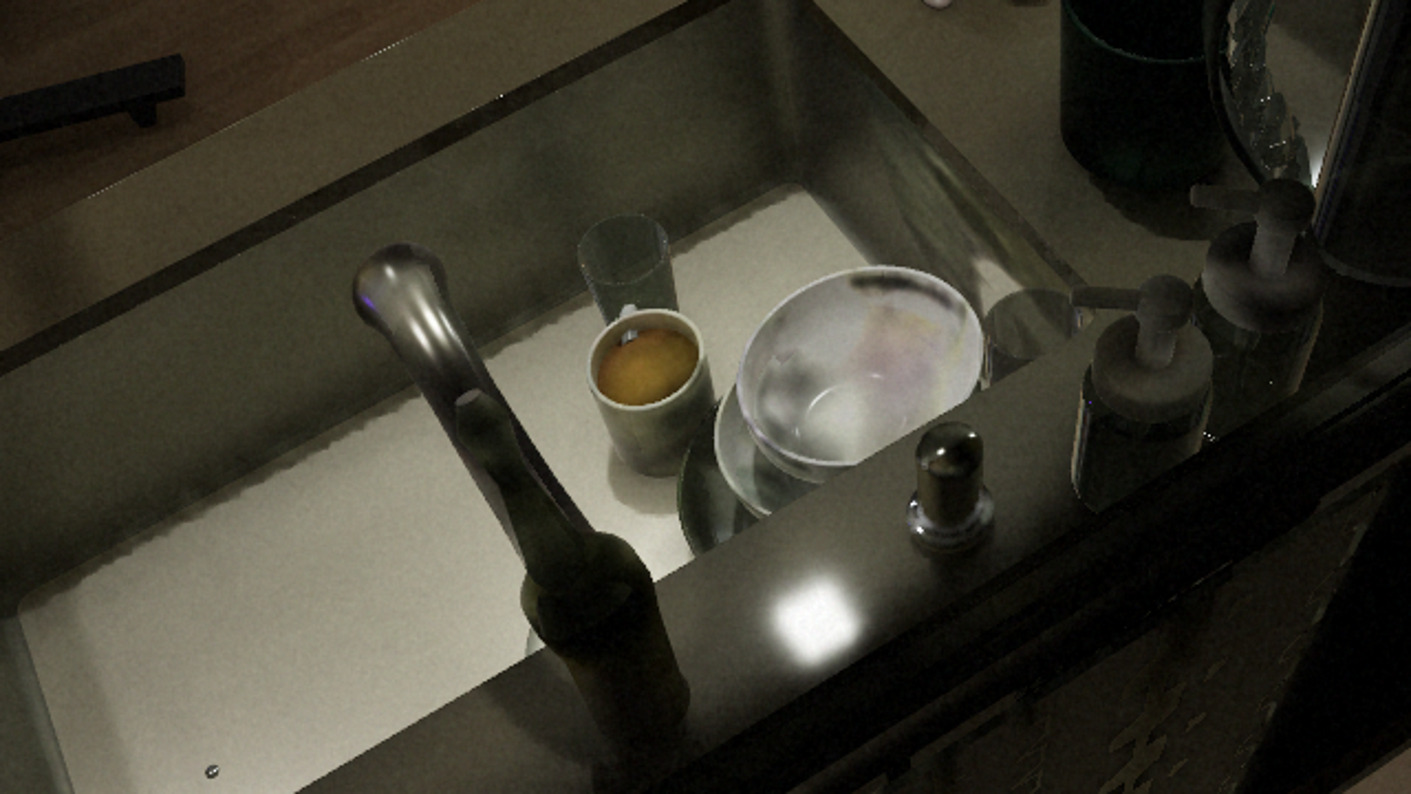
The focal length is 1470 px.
> What's the mug's width?
1. 0.050 m
2. 0.084 m
2.
> What's the camera's distance to the soap dispenser at pixel column 1132, row 398?
1. 0.219 m
2. 0.686 m
3. 0.387 m
4. 0.123 m
2.
